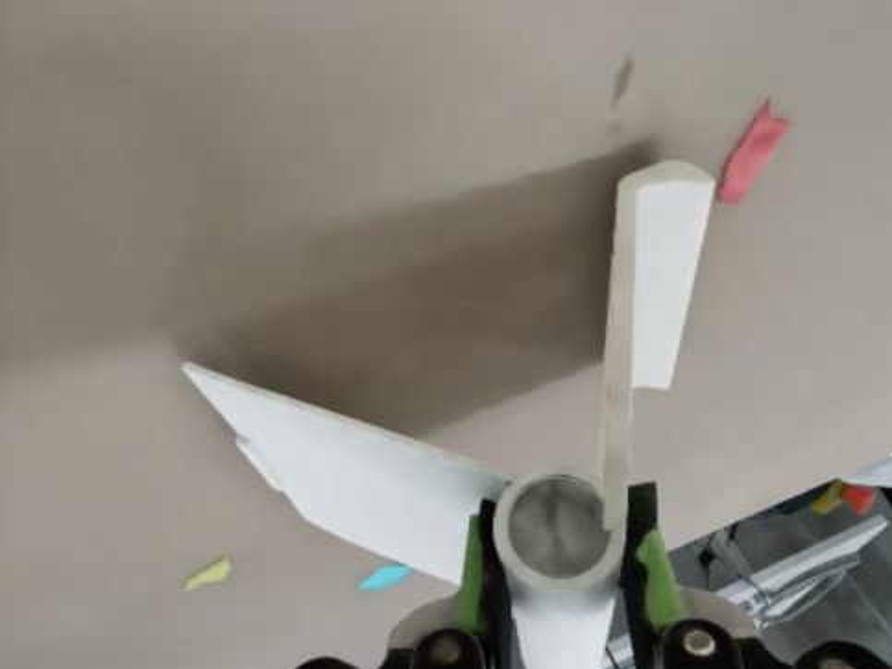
The vertical component of the red paper scrap seen at column 756, row 137's offset from the gripper axis, in the wrist image, is 8.3 cm up.
The arm's lateral step to align the jaws with the red paper scrap seen at column 756, row 137 is 6.3 cm to the right.
The red paper scrap seen at column 756, row 137 lies ahead of the gripper tips, along the gripper axis, by 9.1 cm.
